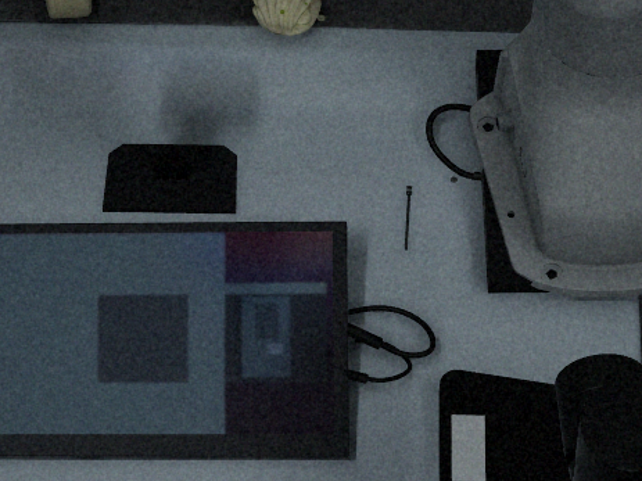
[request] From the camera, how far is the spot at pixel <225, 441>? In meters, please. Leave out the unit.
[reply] 1.74
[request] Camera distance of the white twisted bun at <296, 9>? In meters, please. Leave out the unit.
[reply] 1.93
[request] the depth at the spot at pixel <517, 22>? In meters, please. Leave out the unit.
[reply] 1.95
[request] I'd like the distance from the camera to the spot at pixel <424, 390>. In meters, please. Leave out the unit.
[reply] 1.78
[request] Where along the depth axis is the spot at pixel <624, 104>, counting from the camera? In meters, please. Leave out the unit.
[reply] 1.76
